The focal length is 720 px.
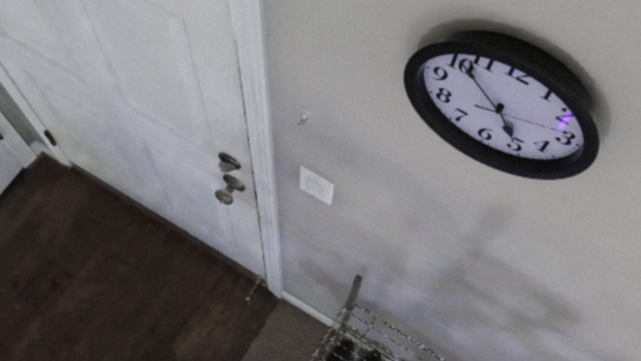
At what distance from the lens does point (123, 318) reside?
2.67 m

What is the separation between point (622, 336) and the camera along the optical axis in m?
1.34

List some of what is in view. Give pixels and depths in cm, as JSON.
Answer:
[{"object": "light switch", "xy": [304, 180], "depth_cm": 153.4}, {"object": "wall clock", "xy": [513, 85], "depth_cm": 84.8}, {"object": "wire shoe rack", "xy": [353, 293], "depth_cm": 194.1}]

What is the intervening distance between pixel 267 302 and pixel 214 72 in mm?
1497

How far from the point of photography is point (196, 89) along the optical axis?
59.46 inches

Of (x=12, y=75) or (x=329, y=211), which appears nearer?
(x=329, y=211)

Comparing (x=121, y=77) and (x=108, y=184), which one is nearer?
(x=121, y=77)

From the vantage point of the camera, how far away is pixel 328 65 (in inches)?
42.63

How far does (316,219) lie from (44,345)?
56.09 inches

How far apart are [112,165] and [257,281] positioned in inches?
26.44

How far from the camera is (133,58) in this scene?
5.013 feet

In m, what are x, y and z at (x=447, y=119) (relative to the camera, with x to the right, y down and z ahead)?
(0.174, -0.083, 0.989)

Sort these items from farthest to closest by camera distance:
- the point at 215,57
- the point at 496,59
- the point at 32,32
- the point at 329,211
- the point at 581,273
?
1. the point at 32,32
2. the point at 329,211
3. the point at 215,57
4. the point at 581,273
5. the point at 496,59

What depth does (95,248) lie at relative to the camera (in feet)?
9.06

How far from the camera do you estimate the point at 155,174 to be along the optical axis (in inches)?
90.11

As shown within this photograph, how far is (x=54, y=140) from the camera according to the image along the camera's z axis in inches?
103.82

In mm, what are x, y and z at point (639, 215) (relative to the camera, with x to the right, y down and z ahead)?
(425, 47, 974)

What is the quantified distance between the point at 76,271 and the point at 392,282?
1420mm
